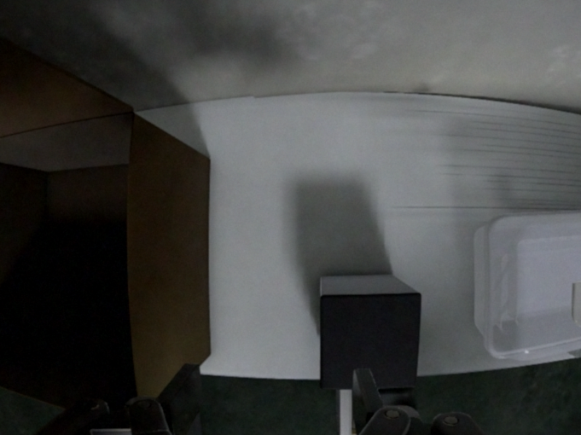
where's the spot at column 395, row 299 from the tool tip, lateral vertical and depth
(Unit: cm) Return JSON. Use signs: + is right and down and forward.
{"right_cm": 9, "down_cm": 0, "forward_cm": 14}
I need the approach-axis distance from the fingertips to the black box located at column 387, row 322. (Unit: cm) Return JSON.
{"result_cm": 14}
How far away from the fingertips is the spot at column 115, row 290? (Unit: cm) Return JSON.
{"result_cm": 36}
